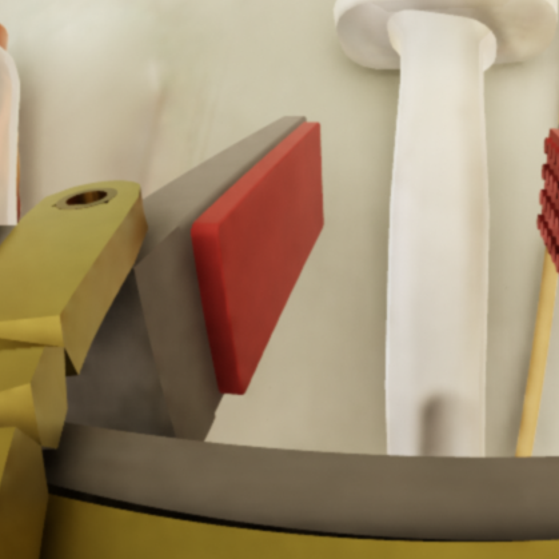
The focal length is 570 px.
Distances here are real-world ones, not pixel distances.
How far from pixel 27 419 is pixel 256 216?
1.92 inches

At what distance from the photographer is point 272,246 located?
0.08 metres

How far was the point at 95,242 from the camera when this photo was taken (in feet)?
0.13

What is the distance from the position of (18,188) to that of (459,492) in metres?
0.21

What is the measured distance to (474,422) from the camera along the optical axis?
107mm

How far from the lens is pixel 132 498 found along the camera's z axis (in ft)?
0.08

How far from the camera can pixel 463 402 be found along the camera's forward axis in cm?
10.6

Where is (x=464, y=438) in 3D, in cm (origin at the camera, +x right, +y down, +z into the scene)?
(3.6, 3.2, 10.5)

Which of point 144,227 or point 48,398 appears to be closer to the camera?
point 48,398

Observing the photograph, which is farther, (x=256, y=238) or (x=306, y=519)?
(x=256, y=238)

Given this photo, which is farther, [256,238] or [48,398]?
[256,238]

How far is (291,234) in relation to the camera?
88 mm

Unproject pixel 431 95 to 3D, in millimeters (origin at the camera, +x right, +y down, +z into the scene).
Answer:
(32, -41, 117)

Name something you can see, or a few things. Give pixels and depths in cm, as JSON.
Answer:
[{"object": "sharpening steel", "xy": [414, 15], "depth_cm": 12.2}]

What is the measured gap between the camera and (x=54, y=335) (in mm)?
31

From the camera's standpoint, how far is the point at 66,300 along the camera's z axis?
1.27 inches

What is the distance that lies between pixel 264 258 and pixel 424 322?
0.158 ft
